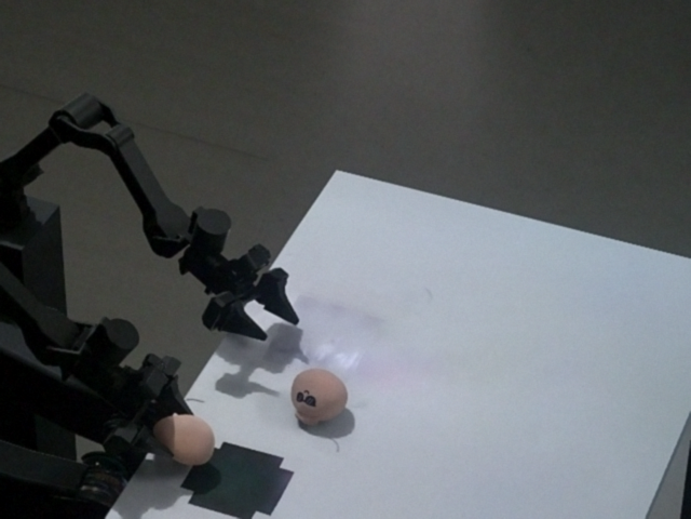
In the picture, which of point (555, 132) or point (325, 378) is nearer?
point (325, 378)

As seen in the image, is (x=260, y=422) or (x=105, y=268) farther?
(x=105, y=268)

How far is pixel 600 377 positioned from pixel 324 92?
6.656ft

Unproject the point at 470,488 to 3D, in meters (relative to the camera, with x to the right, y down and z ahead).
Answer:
(0.196, 0.360, 4.159)

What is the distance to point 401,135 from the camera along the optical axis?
6.120m

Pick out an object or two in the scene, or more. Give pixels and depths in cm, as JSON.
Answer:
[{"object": "rounded peach-colored toy", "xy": [324, 395], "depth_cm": 422.2}]

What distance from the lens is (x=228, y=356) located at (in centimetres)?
439.2

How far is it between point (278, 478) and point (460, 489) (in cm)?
28.8

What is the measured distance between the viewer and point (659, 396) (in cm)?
433.2

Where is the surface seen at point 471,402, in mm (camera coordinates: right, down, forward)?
(205, 234, 4313)

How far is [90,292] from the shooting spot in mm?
5667

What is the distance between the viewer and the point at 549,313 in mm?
4491

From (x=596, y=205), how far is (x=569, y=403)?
1.663 m

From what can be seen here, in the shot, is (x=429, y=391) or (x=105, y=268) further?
(x=105, y=268)

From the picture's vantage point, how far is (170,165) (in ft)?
19.741

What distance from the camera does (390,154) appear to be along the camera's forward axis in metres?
6.065

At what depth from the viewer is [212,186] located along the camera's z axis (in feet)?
19.555

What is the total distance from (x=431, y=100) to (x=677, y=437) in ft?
6.919
